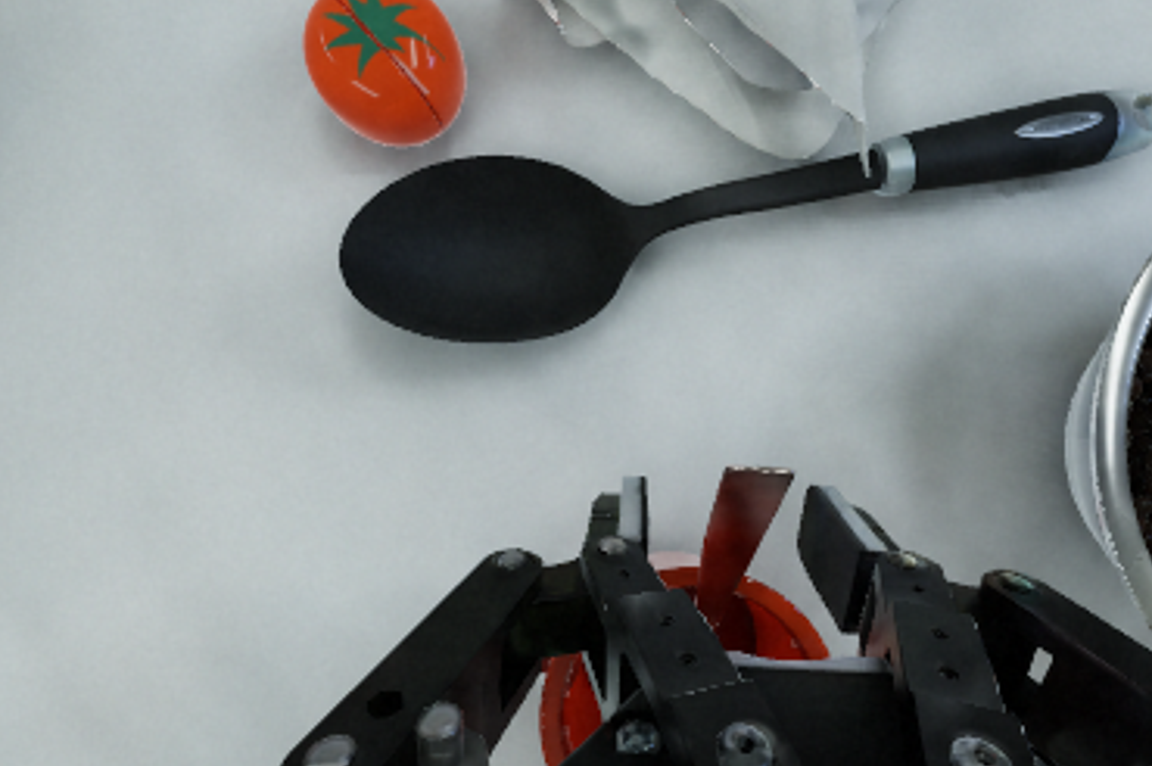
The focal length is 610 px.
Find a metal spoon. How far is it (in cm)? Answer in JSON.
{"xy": [739, 505], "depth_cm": 14.4}
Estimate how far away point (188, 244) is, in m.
0.265
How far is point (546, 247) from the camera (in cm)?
26.2
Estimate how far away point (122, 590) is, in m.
0.266
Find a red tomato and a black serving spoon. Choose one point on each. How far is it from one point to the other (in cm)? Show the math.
Red tomato: pixel (365, 57), depth ≈ 22.3 cm
Black serving spoon: pixel (537, 253), depth ≈ 26.2 cm
Gap across the image ≈ 8.2 cm
Depth gap = 26.2 - 22.3 = 3.9 cm
Straight-line distance = √(gap across the image² + depth gap²) = √(8.2² + 3.9²) = 9.1 cm
